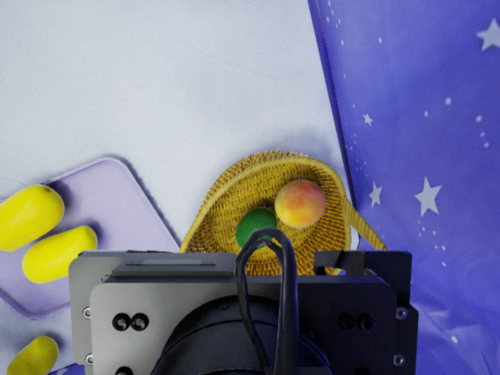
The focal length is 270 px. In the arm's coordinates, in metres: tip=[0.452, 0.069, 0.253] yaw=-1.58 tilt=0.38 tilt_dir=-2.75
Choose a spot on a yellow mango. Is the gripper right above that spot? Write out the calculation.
Yellow mango: at (33, 201)
Going straight down, the gripper lands at: (223, 156)
Offset right in the picture ~ -0.246 m
Offset up in the picture ~ -0.029 m
Picture right, in the arm's axes = (cos(yaw), sin(yaw)) = (cos(-1.58), sin(-1.58)) = (-0.009, -1.000)
Picture up, in the arm's axes = (-sin(yaw), cos(yaw)) = (1.000, -0.009)
Move = offset right * picture right + offset up * picture up = -0.246 * (-0.009, -1.000) + (-0.029) * (1.000, -0.009) = (-0.027, 0.246) m
Target = tip + move = (0.452, 0.069) + (-0.027, 0.246) = (0.425, 0.315) m
Length of the move = sqrt((-0.027)**2 + 0.246**2) = 0.247 m
Lined up (within 0.02 m)? 0.247 >= 0.02, so no
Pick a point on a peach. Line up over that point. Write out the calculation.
Peach: at (291, 211)
Going straight down, the gripper lands at: (223, 156)
Offset right in the picture ~ 0.086 m
Offset up in the picture ~ -0.057 m
Picture right, in the arm's axes = (cos(yaw), sin(yaw)) = (cos(-1.58), sin(-1.58)) = (-0.009, -1.000)
Picture up, in the arm's axes = (-sin(yaw), cos(yaw)) = (1.000, -0.009)
Move = offset right * picture right + offset up * picture up = 0.086 * (-0.009, -1.000) + (-0.057) * (1.000, -0.009) = (-0.058, -0.085) m
Target = tip + move = (0.452, 0.069) + (-0.058, -0.085) = (0.394, -0.016) m
Length of the move = sqrt((-0.058)**2 + (-0.085)**2) = 0.103 m
Lined up before moving (within 0.02 m)? 0.103 >= 0.02, so no
